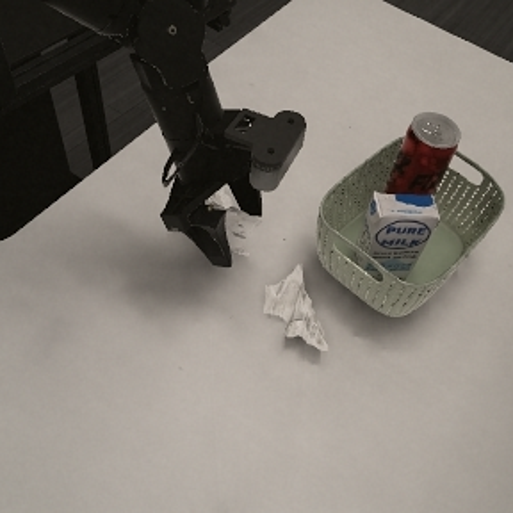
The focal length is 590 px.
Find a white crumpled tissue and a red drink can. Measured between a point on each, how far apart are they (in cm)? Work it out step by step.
White crumpled tissue: pixel (289, 301), depth: about 62.6 cm
Red drink can: pixel (424, 148), depth: about 61.6 cm
Difference across the image: about 21.5 cm
Depth difference = 62.6 - 61.6 = 1.0 cm
Distance = sqrt(difference across the image^2 + depth difference^2) = sqrt(21.5^2 + 1.0^2) = 21.5 cm
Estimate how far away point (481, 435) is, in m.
0.59
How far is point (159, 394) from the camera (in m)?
0.55
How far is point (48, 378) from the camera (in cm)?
53.9
